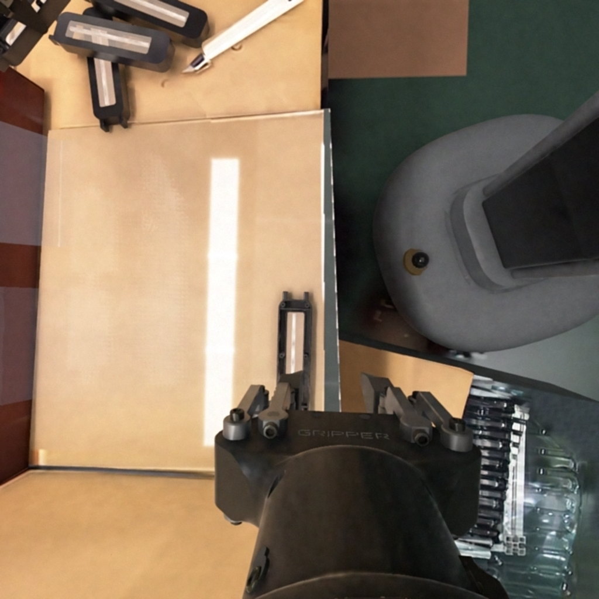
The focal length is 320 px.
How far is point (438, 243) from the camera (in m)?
0.767
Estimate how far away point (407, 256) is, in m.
0.776
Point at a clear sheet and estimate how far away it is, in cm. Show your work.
Pixel: (66, 186)
Edges: (94, 245), (97, 138)
Size in the image = √((97 - 94)² + (245 - 138)²) = 107 px
Real size ≈ 10.8 cm
Depth = focal length × real size / size in the image = 320 × 10.8 / 107 = 32.3 cm
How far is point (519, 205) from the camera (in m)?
0.548
